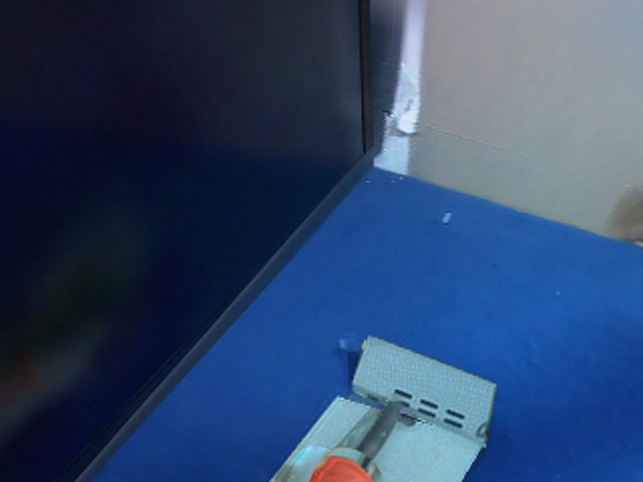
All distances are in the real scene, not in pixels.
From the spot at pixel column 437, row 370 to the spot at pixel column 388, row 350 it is 28 mm.
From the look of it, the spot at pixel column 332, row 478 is 500 mm from the camera.
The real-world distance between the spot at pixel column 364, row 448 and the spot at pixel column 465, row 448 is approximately 55 mm.
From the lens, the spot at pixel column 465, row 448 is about 561 mm away.
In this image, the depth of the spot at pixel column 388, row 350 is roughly 591 mm.
